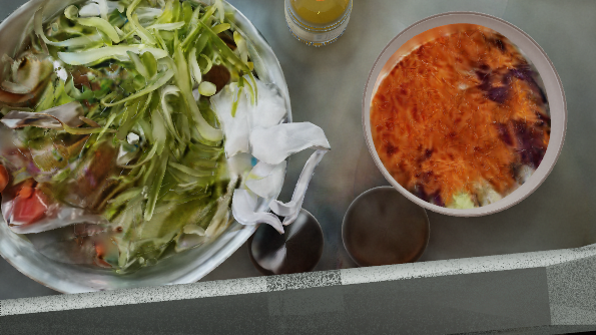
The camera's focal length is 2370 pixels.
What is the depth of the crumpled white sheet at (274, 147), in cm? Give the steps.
Physical size ≈ 19.4 cm
Opposite edges: (261, 82), (290, 223)
Size in the image = √((290 - 261)² + (223 - 82)²) = 144 px
Distance from the camera = focal length · physical size / size in the image = 2370 · 19.4 / 144 = 319.3 cm
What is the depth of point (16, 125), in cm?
302.0
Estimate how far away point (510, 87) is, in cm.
306.7
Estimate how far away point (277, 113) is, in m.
3.02
